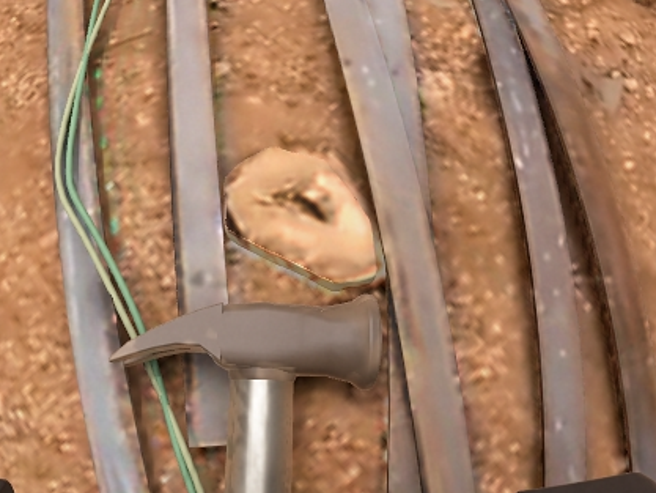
> I'm curious how wide the tan stone near (329, 221) is.
0.042 metres.
> From the camera's point of view, is the tan stone near (329, 221) or the long steel strip near (70, 35) farther away?
The long steel strip.
> The tan stone near (329, 221), length end to end?
0.060 metres.
